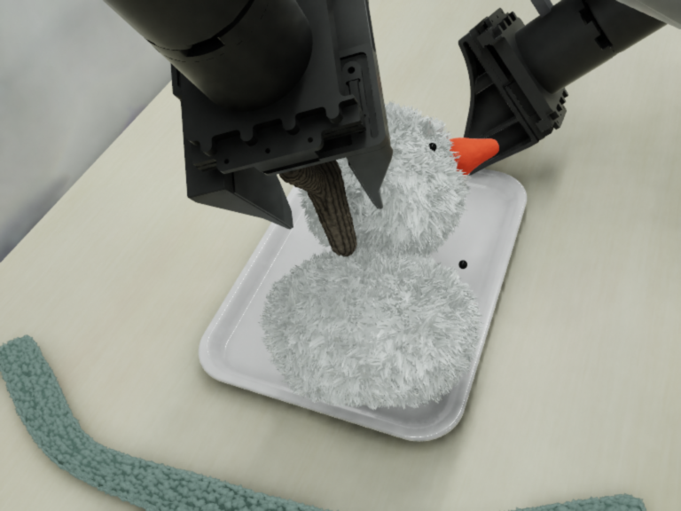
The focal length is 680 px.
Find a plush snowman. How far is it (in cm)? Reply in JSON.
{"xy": [337, 334], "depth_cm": 34.9}
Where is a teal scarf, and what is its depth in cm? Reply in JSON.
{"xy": [168, 484], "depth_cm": 42.4}
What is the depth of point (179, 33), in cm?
24.0
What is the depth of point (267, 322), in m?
0.403
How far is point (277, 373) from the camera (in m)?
0.488
